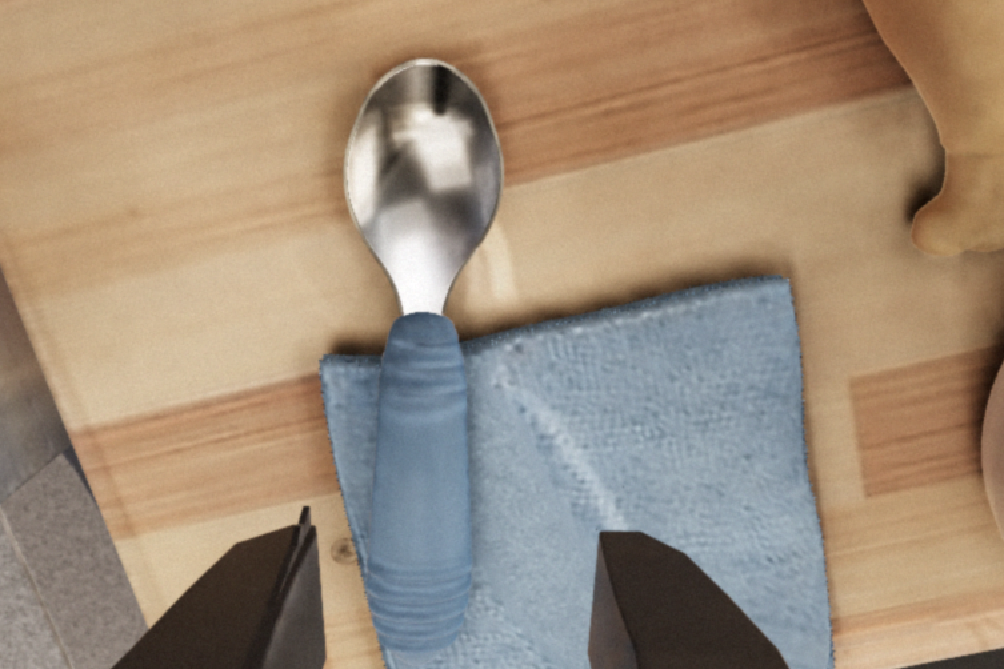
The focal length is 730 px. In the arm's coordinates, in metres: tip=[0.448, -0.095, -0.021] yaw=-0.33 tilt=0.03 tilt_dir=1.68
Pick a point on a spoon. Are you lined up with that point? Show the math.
Spoon: at (447, 141)
Where the gripper would land: (458, 449)
Gap right in the picture ≈ -0.003 m
Gap up in the picture ≈ 0.061 m
Picture right, in the arm's axes = (cos(yaw), sin(yaw)) = (cos(-0.33), sin(-0.33)) = (0.946, -0.324)
Picture up, in the arm's axes = (-sin(yaw), cos(yaw)) = (0.324, 0.946)
Move = gap right × picture right + gap up × picture up = -0.003 × (0.946, -0.324) + 0.061 × (0.324, 0.946) = (0.017, 0.059) m
Target = tip + move = (0.448, -0.095) + (0.017, 0.059) = (0.465, -0.036) m
Length of the move = √(0.017² + 0.059²) = 0.061 m
Lined up (within 0.02 m)? 0.061 ≥ 0.02, so no
